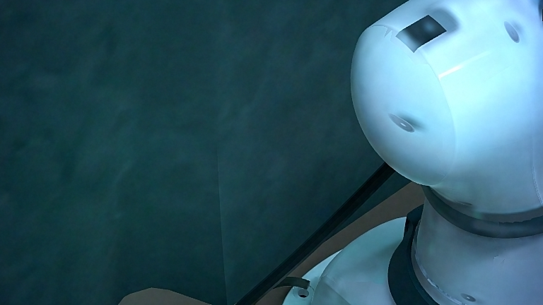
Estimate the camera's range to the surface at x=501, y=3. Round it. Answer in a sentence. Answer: In camera coordinates, the surface at x=501, y=3 has a depth of 78 centimeters.
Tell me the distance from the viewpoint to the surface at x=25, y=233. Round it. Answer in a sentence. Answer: The distance between the lens and the surface at x=25, y=233 is 97 centimeters.
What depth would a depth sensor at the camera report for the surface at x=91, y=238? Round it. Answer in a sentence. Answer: Measured from the camera, the surface at x=91, y=238 is 103 centimeters away.
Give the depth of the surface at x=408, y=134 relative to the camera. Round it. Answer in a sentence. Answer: From the lens, the surface at x=408, y=134 is about 77 centimeters away.
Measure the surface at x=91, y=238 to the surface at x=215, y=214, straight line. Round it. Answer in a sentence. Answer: Measured point to point, the surface at x=91, y=238 and the surface at x=215, y=214 are 10 centimeters apart.
